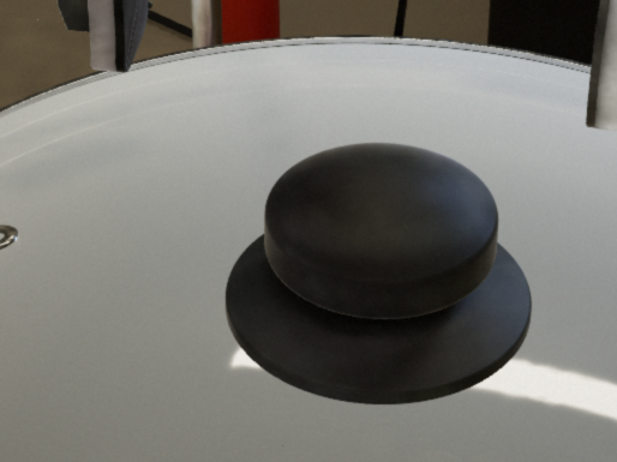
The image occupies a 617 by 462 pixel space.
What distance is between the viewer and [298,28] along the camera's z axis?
2.244 meters

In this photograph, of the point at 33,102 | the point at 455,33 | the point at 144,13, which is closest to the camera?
the point at 144,13

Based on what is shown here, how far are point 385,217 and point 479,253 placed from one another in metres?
0.019

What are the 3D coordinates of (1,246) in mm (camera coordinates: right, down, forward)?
(-63, 3, 627)

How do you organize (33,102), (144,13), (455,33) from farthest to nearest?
(455,33) → (33,102) → (144,13)

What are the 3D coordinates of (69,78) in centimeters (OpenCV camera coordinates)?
(-17.0, -10.8, 218.8)

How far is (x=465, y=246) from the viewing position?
577 millimetres

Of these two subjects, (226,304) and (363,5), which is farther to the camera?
(363,5)

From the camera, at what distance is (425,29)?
7.368ft

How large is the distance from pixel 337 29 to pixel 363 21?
22 millimetres

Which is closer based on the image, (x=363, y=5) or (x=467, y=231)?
(x=467, y=231)

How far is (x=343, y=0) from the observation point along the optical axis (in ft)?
7.463

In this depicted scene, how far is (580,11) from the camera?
930 mm

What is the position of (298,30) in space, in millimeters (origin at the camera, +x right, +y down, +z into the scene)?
(-7, -146, 2242)

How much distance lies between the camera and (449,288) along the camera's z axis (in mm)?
576

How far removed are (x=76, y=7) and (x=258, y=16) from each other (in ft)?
1.215

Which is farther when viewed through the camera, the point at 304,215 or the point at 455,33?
the point at 455,33

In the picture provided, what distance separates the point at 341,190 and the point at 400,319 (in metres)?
0.027

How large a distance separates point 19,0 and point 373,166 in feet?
5.590

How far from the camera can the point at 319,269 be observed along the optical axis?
57.3 cm

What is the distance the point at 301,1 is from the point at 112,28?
1.722 metres

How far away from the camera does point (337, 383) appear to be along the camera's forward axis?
57.8 centimetres

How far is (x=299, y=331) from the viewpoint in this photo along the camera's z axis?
1.923 feet
